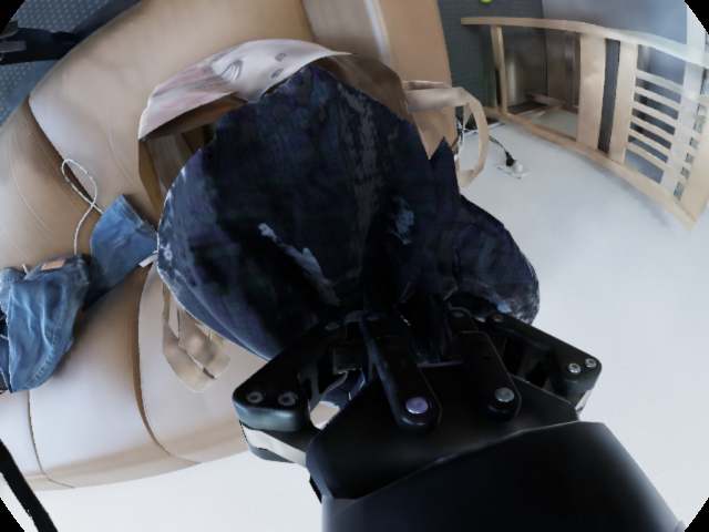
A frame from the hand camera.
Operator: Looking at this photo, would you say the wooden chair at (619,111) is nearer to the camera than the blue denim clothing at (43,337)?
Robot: no
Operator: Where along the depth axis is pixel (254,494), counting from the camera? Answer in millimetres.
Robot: 393
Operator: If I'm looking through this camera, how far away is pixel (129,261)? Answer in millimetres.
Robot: 551
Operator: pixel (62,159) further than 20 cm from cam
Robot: yes
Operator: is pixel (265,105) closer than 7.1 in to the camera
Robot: yes
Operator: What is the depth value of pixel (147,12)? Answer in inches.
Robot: 11
